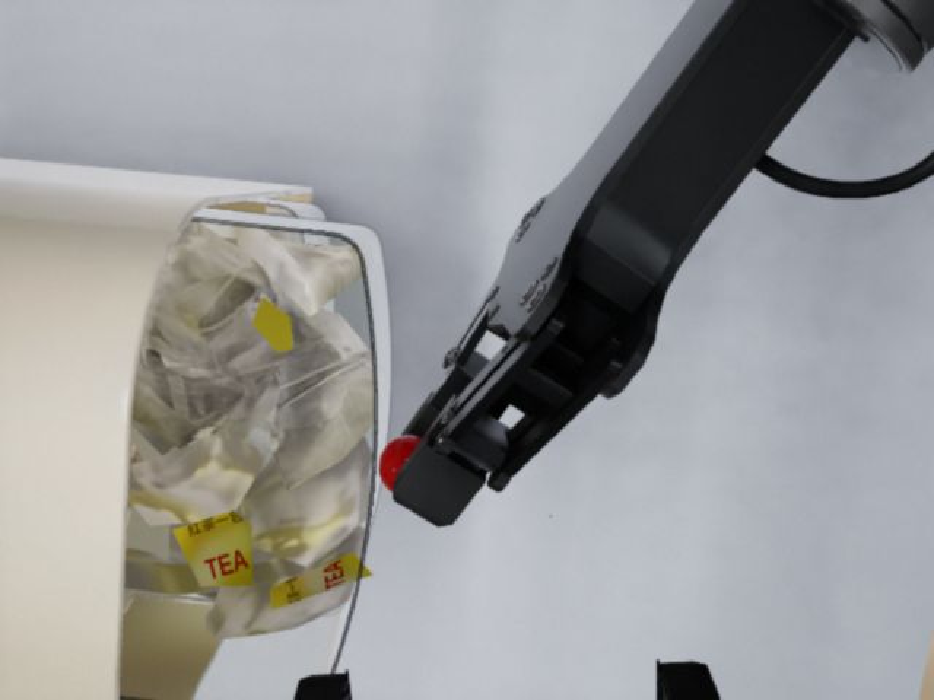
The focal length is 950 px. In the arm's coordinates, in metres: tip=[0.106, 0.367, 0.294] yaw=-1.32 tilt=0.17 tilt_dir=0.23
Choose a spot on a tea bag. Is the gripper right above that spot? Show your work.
Tea bag: pixel (314, 279)
Spot straight below the gripper: (486, 404)
Gap right in the picture ≈ -0.041 m
Gap up in the picture ≈ 0.070 m
Picture right, in the arm's axes = (cos(yaw), sin(yaw)) = (cos(-1.32), sin(-1.32)) = (0.248, -0.969)
Picture up, in the arm's axes = (-sin(yaw), cos(yaw)) = (0.969, 0.248)
Move = gap right × picture right + gap up × picture up = -0.041 × (0.248, -0.969) + 0.070 × (0.969, 0.248) = (0.058, 0.057) m
Target = tip + move = (0.106, 0.367) + (0.058, 0.057) = (0.164, 0.424) m
Length of the move = √(0.058² + 0.057²) = 0.081 m
Lined up (within 0.02 m)? 0.081 ≥ 0.02, so no
